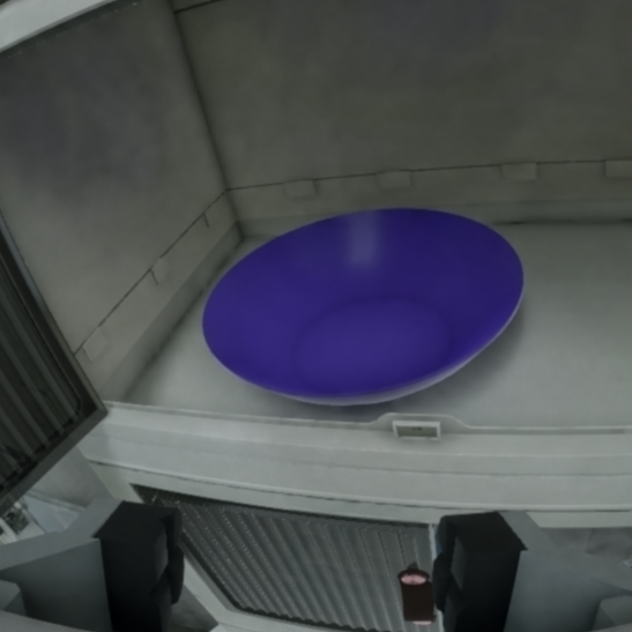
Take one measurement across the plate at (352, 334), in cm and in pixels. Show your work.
Actual span ≈ 19.5 cm
Opposite edges: (205, 339), (523, 276)
Apparent span = √((523 − 205)² + (339 − 276)²) = 324 px
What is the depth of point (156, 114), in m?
0.411
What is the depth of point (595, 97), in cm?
37.1
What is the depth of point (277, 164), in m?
0.489
